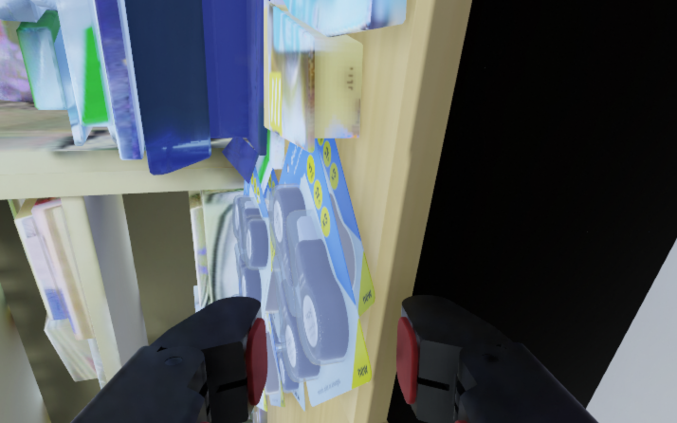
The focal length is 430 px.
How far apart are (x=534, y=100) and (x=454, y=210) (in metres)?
0.065

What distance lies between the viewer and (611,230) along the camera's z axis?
284 millimetres

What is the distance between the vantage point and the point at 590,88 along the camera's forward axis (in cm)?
23.0

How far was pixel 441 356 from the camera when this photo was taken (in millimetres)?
165

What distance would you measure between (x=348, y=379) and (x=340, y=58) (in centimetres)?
15.8

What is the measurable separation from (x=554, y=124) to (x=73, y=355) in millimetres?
699

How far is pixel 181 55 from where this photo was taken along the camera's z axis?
388 mm

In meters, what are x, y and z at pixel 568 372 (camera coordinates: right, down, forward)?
(0.189, 0.133, 0.344)

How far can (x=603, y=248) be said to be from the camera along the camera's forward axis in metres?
0.289

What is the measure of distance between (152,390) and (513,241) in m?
0.212

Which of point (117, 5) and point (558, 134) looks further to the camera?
point (117, 5)

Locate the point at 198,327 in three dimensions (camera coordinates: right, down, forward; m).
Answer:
(-0.059, 0.050, 0.178)

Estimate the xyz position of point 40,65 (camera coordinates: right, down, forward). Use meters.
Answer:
(-0.281, -0.134, 0.422)

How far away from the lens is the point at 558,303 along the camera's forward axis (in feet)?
0.984

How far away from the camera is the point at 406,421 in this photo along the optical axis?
304 mm

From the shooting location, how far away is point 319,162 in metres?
0.234

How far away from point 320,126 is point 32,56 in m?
0.355

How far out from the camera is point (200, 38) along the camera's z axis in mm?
391

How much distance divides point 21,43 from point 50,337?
390 mm

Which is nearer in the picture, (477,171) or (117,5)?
(477,171)
